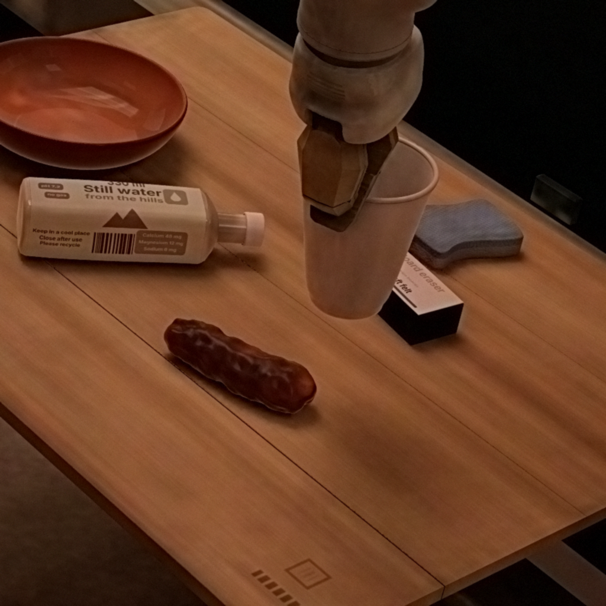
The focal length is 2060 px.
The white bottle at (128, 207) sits 1.73m from the camera.
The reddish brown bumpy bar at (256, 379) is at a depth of 1.60m.
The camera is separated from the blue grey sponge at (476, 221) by 1.88m.
